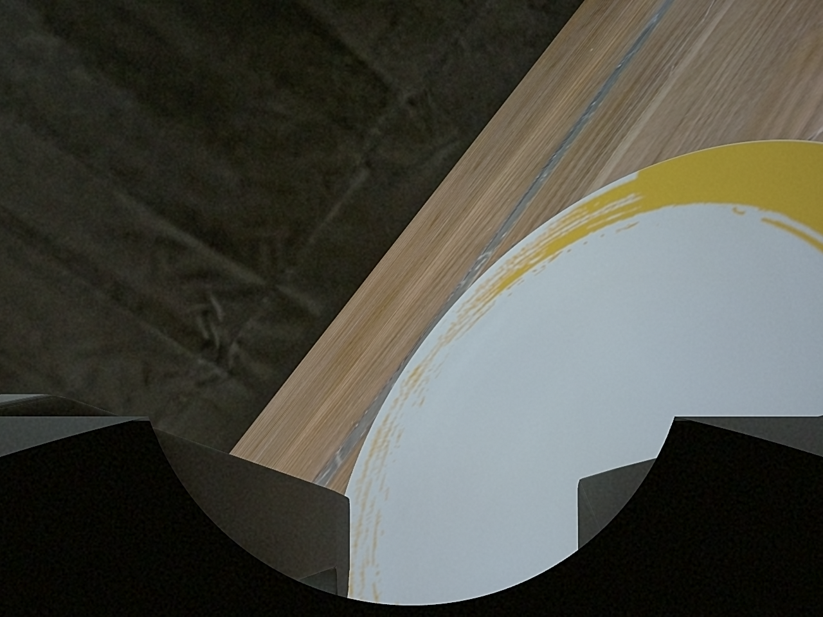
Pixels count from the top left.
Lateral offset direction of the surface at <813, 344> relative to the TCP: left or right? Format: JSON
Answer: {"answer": "right"}
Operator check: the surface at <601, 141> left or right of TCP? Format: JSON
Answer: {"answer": "right"}
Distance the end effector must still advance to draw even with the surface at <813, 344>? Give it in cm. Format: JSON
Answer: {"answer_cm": 5.9}
